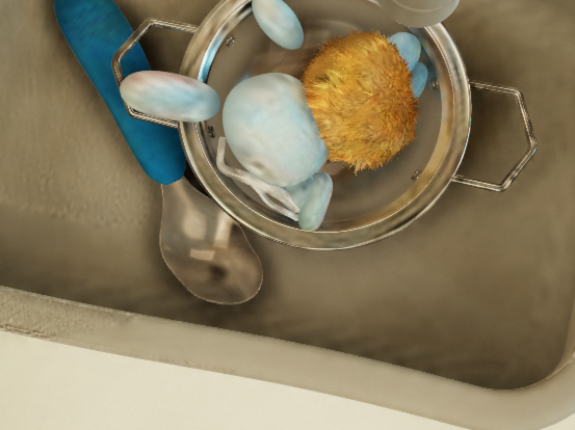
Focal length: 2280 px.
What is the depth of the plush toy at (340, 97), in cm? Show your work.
Physical size ~ 8.0 cm
Endpoints: (247, 183), (411, 34)
Size in pixels = sqrt((411 - 247)**2 + (183 - 34)**2) = 222 px
Depth = focal length * physical size / size in pixels = 2280 * 8.0 / 222 = 82.2 cm
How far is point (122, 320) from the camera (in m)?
0.73
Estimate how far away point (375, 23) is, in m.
0.81
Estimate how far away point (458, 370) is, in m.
0.80
